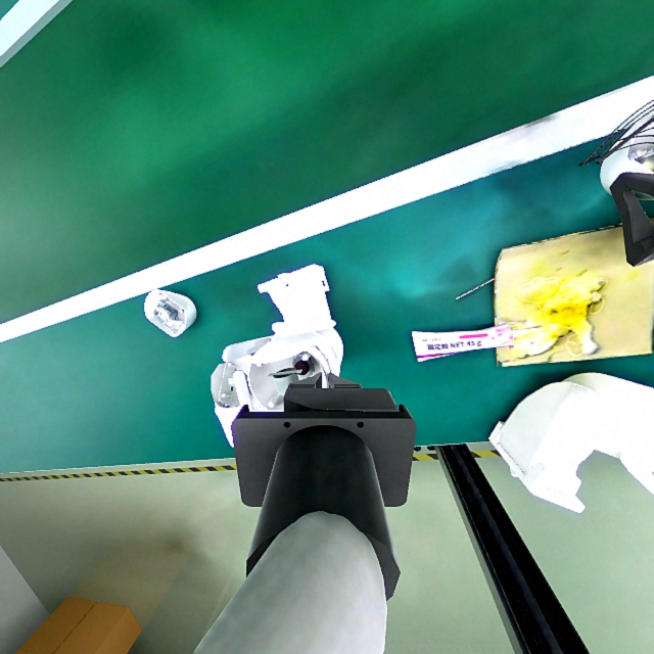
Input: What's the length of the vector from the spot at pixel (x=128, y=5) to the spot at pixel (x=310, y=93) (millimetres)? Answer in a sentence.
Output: The vector from the spot at pixel (x=128, y=5) to the spot at pixel (x=310, y=93) has a length of 319 mm.
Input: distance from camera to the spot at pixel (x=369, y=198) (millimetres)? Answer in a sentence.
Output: From the lens, the spot at pixel (x=369, y=198) is about 293 mm away.
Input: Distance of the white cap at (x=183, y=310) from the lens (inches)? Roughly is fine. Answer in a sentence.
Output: The white cap at (x=183, y=310) sits 14 in from the camera.
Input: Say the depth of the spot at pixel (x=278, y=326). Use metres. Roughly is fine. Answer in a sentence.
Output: The spot at pixel (x=278, y=326) has a depth from the camera of 0.17 m.
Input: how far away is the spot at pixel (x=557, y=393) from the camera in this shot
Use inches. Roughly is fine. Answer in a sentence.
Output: The distance between the lens and the spot at pixel (x=557, y=393) is 10 in.
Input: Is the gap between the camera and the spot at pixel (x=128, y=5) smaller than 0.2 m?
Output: No.
